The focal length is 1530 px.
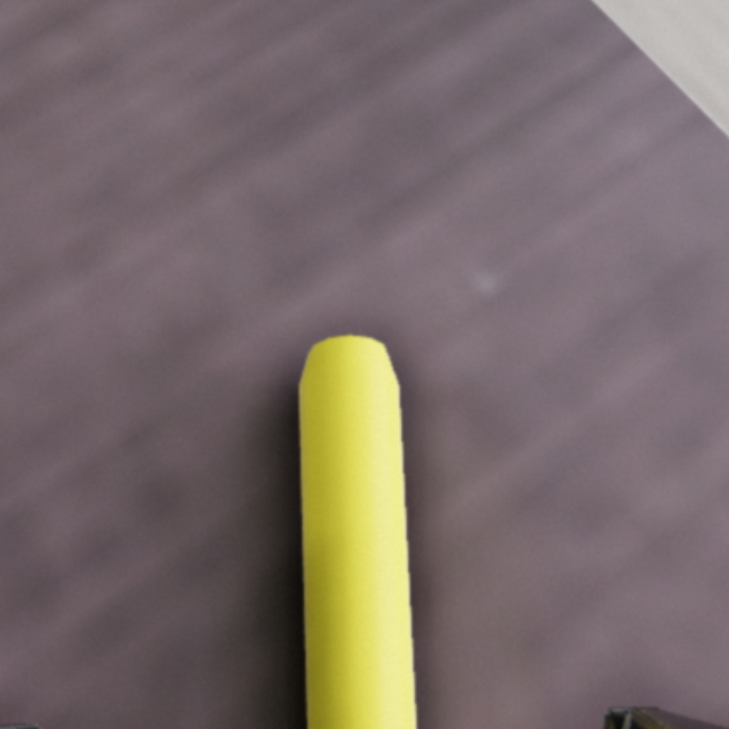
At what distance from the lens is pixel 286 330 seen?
136 millimetres

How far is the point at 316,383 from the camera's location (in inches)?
4.94

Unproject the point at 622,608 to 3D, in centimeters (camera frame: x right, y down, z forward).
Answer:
(2.1, 2.0, 12.6)

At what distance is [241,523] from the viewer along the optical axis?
12.7cm

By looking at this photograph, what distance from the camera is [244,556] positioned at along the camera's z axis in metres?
0.126

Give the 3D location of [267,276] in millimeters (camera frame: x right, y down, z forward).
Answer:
(-9, -8, 138)

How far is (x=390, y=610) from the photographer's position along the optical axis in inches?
4.59

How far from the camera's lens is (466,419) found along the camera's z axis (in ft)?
0.436

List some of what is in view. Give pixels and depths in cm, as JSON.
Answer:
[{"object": "yellow screwdriver", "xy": [356, 650], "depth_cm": 11.4}]

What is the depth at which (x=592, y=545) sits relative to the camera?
0.128 m

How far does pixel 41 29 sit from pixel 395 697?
74 mm

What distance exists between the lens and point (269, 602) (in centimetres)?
12.4
